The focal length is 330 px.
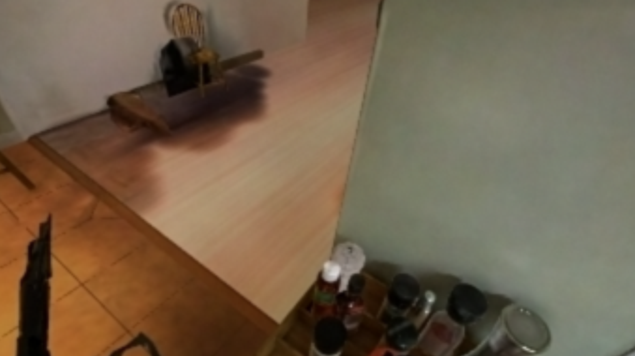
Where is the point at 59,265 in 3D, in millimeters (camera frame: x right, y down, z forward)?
(-1256, 432, 1649)

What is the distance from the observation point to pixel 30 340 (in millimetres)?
87

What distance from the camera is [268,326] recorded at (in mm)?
1499

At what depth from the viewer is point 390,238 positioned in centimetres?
55.5

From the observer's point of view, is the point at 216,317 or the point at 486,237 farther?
the point at 216,317

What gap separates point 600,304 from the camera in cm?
38.8

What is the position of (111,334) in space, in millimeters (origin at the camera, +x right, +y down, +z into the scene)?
(-875, 674, 1423)

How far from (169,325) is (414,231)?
4.526ft

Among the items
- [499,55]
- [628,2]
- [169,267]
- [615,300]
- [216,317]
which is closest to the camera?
[628,2]

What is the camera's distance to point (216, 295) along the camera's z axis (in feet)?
5.241

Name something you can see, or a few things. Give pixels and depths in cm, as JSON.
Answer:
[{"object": "jar", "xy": [398, 302], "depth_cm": 50.8}, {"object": "container", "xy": [457, 304], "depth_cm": 44.6}, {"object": "dark sauce bottle", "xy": [347, 311], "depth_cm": 51.4}]

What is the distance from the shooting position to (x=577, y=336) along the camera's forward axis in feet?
1.405

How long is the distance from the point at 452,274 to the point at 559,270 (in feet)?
0.486

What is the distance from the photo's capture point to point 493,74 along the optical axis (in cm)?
34.0

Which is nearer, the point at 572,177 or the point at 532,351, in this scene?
the point at 572,177

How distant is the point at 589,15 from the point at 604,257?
0.867 ft

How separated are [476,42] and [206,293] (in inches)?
63.25

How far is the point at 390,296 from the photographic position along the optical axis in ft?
1.697
